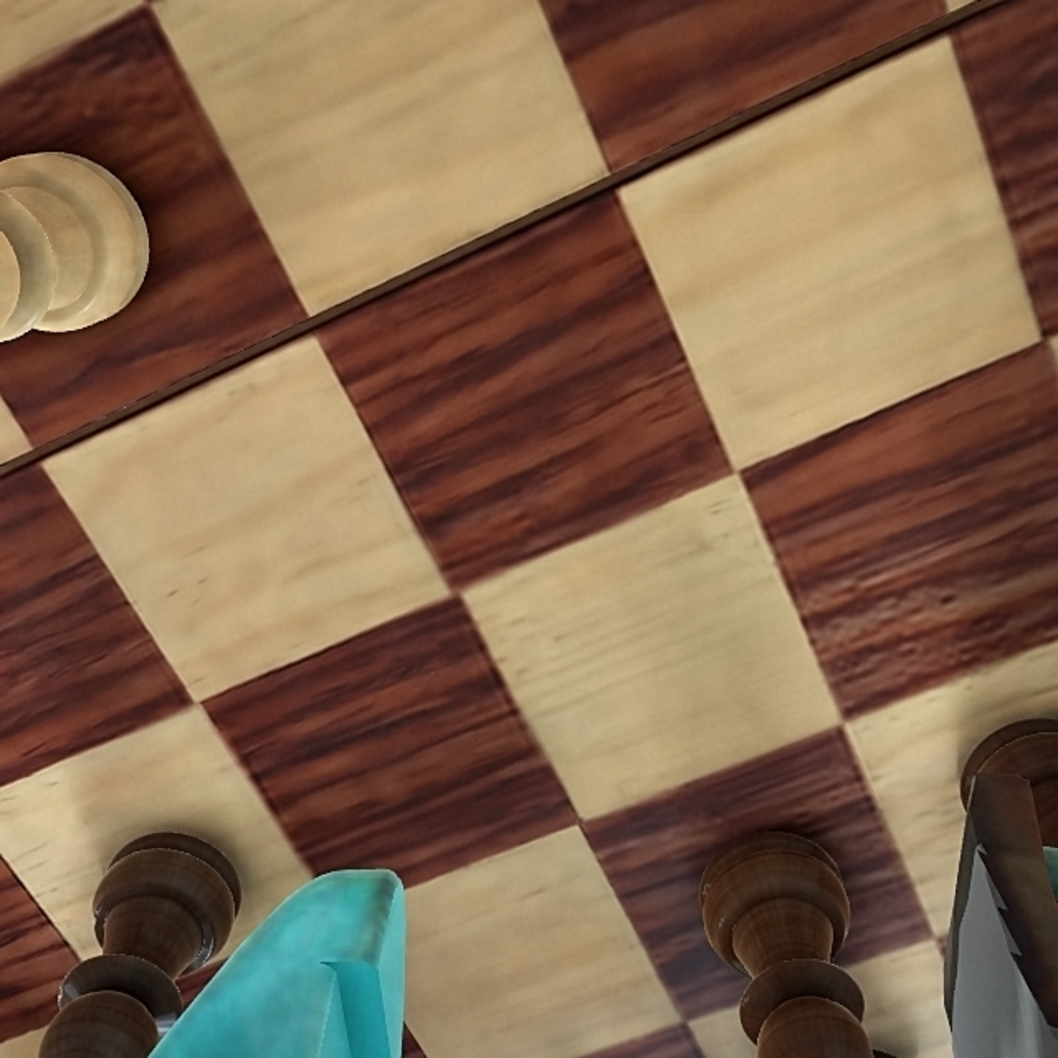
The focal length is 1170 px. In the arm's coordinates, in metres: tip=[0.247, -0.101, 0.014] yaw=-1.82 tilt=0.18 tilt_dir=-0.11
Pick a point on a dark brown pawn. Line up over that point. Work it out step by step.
Dark brown pawn: pixel (767, 923)
Spot straight below the gripper: (664, 534)
Error right in the picture ~ 0.009 m
Error up in the picture ~ -0.039 m
Picture right, in the arm's axes = (cos(yaw), sin(yaw)) = (cos(-1.82), sin(-1.82)) = (-0.247, -0.969)
Picture up, in the arm's axes = (-sin(yaw), cos(yaw)) = (0.969, -0.247)
Move = error right * picture right + error up * picture up = 0.009 * (-0.247, -0.969) + (-0.039) * (0.969, -0.247) = (-0.040, 0.001) m
Target = tip + move = (0.247, -0.101) + (-0.040, 0.001) = (0.207, -0.100) m
Distance to move = sqrt((-0.040)**2 + 0.001**2) = 0.040 m
Lined up before the move (within 0.02 m)? 0.040 >= 0.02, so no
